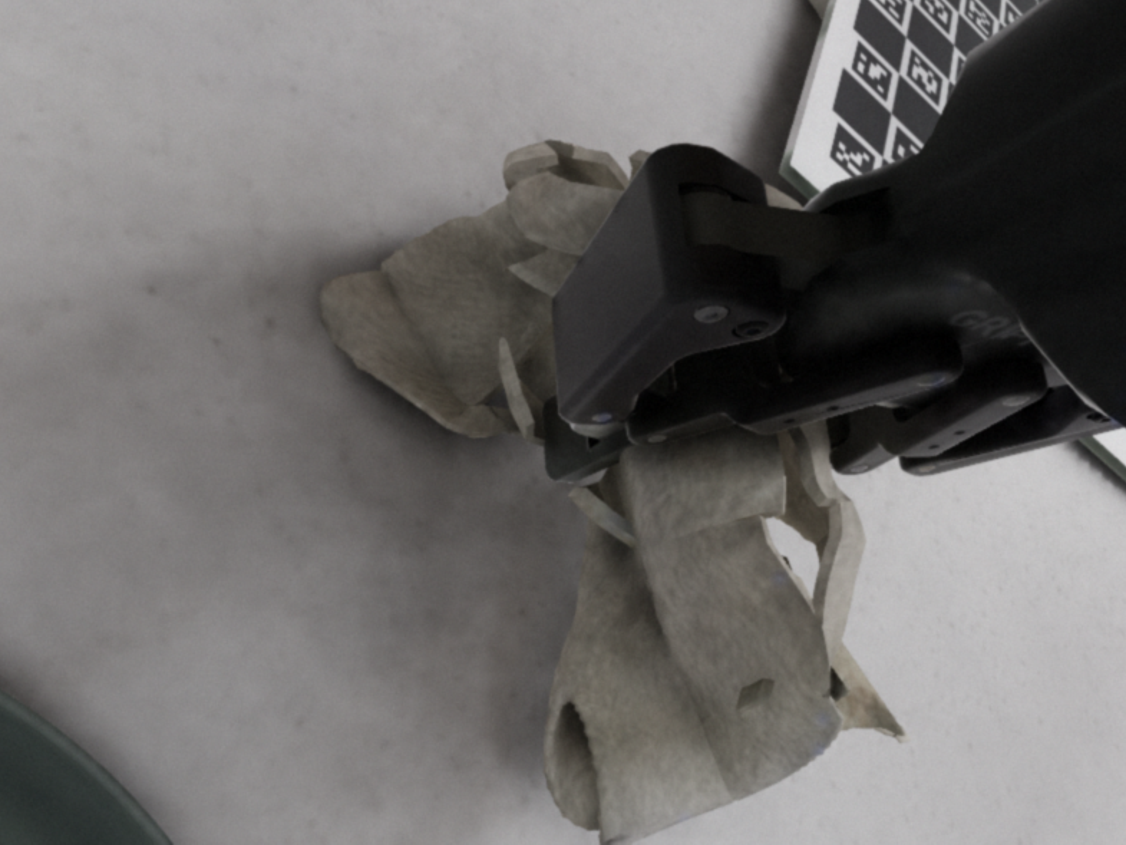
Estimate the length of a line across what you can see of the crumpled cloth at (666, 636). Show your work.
Physical span ≈ 6.5 cm
Edge pixels: (558, 661), (851, 595)
Span in the image = √((851 - 558)² + (661 - 595)²) = 300 px
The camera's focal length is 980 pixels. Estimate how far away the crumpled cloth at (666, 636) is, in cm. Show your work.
Distance = focal length × physical span / span in the image = 980 × 6.5 / 300 = 21.2 cm
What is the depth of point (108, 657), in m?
0.205
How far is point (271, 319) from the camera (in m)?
0.255
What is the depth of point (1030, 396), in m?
0.184
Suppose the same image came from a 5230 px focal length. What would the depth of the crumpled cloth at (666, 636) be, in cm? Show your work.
Distance = focal length × physical span / span in the image = 5230 × 6.5 / 300 = 113.3 cm
